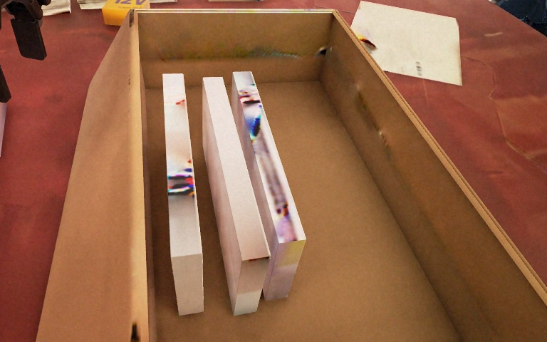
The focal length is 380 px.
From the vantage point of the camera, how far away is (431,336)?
33.4 centimetres

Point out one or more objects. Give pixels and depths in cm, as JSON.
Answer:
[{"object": "white paper sheet", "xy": [434, 45], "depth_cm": 71.7}]

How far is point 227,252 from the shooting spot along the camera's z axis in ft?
1.064

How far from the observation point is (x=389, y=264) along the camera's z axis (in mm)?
379

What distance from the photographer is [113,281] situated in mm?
236

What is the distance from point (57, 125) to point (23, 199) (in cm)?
11.6

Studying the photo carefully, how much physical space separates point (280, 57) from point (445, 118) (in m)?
0.262

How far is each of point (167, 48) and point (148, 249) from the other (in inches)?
11.12

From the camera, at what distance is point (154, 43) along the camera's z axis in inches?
18.84

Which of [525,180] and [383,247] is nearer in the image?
[383,247]

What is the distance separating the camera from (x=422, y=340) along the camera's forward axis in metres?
0.331

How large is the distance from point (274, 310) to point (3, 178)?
0.318m

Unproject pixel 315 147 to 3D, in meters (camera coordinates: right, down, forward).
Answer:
(0.053, -0.031, 0.483)

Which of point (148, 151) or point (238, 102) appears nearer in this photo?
point (238, 102)

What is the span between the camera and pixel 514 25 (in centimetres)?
82.8

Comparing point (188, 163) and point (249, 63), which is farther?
point (249, 63)

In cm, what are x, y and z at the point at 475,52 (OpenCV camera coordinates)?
(38.5, -22.6, 72.0)

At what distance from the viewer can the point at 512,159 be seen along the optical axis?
51.7 centimetres
